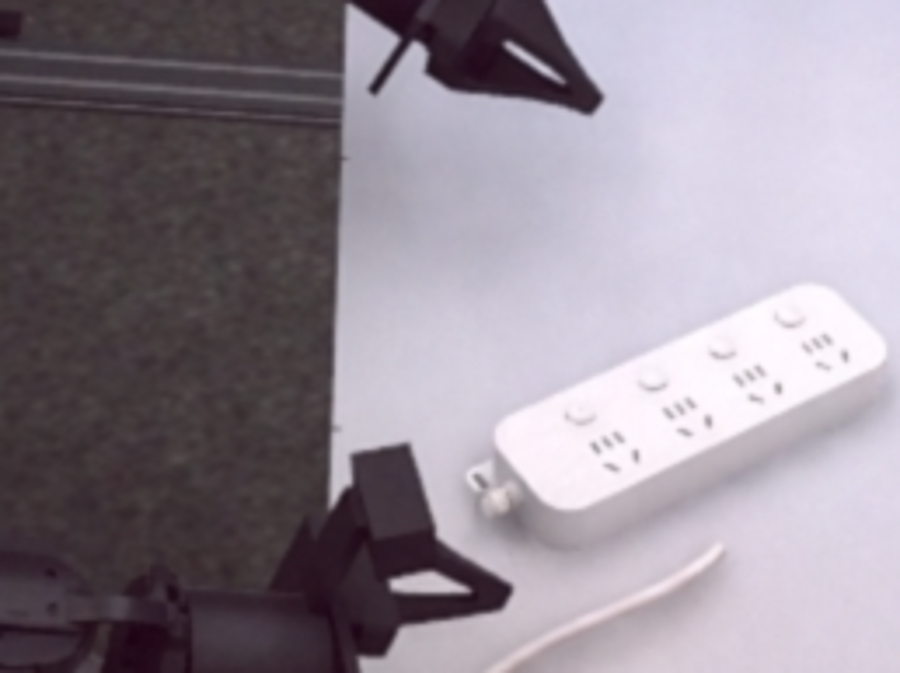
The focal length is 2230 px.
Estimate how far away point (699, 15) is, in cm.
134.4
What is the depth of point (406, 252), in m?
1.177
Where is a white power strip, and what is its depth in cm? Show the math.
Position in the image: (716, 374)
Edge pixels: (646, 352), (710, 484)
Span in pixels = sqrt((710 - 646)^2 + (484 - 352)^2) = 147 px
Real span ≈ 7.4 cm
Distance from the camera = focal length * real span / span in pixels = 2230 * 7.4 / 147 = 112.3 cm
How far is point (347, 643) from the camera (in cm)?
82.4
